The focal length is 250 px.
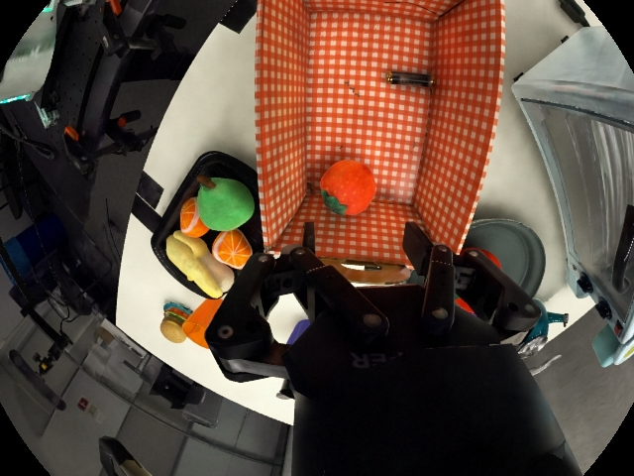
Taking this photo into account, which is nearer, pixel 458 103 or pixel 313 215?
pixel 458 103

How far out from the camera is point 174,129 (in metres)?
0.27

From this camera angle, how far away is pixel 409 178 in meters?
0.26

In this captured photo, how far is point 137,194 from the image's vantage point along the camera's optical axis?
32.9cm

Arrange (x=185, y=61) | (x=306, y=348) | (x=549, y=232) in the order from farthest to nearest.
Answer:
(x=185, y=61) → (x=549, y=232) → (x=306, y=348)

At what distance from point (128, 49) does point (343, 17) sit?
0.24 meters

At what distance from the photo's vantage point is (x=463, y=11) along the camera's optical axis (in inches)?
4.63

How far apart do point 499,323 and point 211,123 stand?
1.069 ft

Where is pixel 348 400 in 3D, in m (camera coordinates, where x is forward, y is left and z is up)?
(0.043, -0.006, -0.034)

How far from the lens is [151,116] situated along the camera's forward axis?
0.99 meters

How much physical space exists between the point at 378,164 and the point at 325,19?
0.17 meters

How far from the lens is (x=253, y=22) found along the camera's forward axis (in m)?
0.19

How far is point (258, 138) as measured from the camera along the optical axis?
0.17 metres

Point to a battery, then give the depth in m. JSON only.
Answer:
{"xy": [415, 78], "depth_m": 0.190}

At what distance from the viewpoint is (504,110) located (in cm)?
19.9

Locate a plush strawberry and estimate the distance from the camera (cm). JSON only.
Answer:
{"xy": [342, 186], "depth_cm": 22.2}

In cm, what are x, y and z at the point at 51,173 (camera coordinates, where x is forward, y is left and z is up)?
(28.5, 56.3, 13.7)

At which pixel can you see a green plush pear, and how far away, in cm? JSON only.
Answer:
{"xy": [219, 201], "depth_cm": 22.6}

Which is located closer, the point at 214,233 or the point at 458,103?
the point at 458,103

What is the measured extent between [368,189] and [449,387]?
0.21 m
